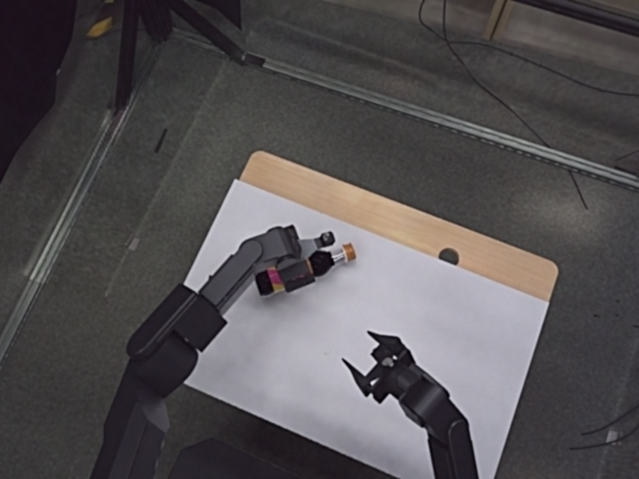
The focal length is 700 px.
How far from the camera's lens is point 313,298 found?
1.617 metres

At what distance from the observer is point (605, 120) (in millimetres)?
2500

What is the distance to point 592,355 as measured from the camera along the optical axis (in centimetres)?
223.9

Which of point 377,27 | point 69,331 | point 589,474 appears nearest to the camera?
point 589,474

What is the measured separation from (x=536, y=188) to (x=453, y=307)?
0.978 meters

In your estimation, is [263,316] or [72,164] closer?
[263,316]

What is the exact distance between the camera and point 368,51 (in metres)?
2.589

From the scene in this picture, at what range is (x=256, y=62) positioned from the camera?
252.4cm

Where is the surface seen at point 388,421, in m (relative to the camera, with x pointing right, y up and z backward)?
(0.151, -0.399, -1.531)

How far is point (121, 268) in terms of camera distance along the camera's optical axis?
2.330 metres

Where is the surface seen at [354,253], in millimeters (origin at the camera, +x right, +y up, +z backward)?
(80, -32, -1599)

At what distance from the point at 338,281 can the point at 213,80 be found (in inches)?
48.18

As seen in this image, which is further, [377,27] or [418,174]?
[377,27]

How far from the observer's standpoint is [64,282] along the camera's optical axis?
231.5cm

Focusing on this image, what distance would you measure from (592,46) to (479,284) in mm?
1422

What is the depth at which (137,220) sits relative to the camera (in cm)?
238.2

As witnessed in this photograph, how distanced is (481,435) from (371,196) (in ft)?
2.005

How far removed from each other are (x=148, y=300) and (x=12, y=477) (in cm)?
66.6

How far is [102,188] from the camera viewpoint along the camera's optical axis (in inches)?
95.24

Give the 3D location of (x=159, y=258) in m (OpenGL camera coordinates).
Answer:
(-0.534, -0.064, -2.340)

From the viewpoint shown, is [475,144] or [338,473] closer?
[338,473]

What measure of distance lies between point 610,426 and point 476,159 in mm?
973

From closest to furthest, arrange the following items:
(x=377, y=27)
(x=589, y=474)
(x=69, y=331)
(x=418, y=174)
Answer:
1. (x=589, y=474)
2. (x=69, y=331)
3. (x=418, y=174)
4. (x=377, y=27)
